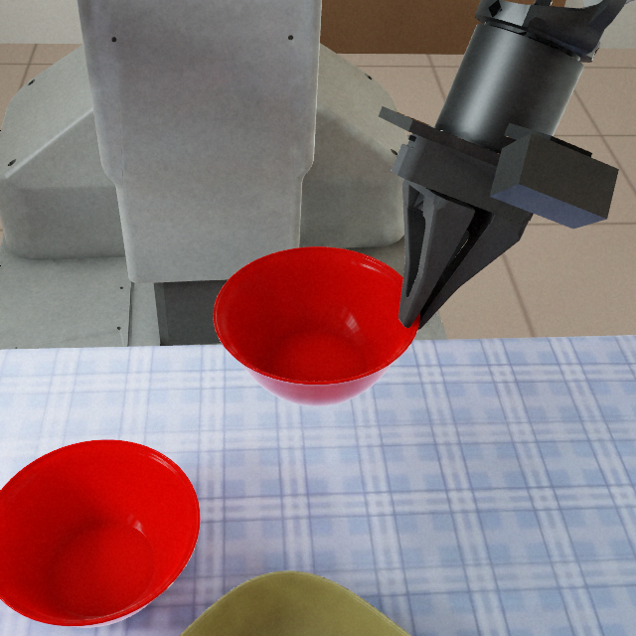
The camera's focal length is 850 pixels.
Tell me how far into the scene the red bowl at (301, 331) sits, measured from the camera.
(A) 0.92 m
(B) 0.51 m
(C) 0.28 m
(B) 0.51 m
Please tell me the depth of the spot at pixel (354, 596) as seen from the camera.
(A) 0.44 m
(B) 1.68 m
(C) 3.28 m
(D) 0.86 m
(A) 0.44 m
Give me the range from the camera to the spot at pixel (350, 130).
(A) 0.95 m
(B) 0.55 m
(A) 0.95 m
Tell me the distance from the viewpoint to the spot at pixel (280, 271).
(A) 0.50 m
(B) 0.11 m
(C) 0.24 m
(A) 0.50 m
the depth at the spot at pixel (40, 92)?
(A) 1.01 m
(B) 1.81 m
(A) 1.01 m
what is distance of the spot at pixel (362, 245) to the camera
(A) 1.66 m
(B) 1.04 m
(B) 1.04 m
